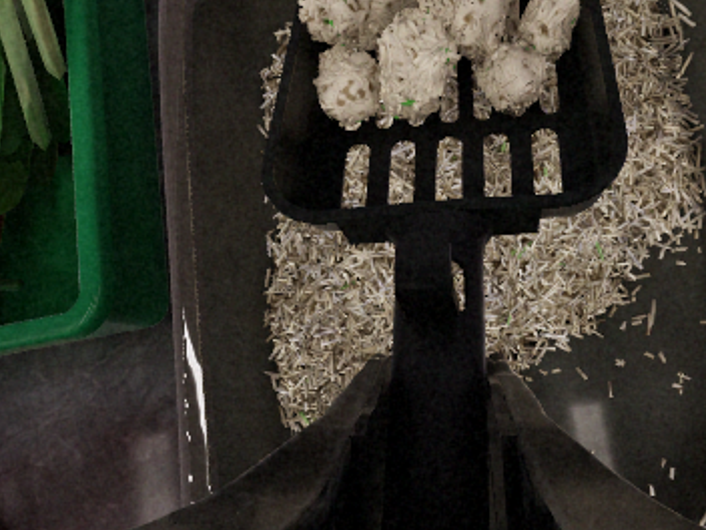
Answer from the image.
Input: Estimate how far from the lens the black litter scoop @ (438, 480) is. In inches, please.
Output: 4.3 in
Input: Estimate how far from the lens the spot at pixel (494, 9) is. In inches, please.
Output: 6.4 in
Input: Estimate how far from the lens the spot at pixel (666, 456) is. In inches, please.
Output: 9.0 in
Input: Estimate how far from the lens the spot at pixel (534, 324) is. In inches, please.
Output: 10.0 in
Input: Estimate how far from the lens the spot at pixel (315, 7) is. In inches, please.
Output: 7.2 in
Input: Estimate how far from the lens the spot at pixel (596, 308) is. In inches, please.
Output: 9.8 in
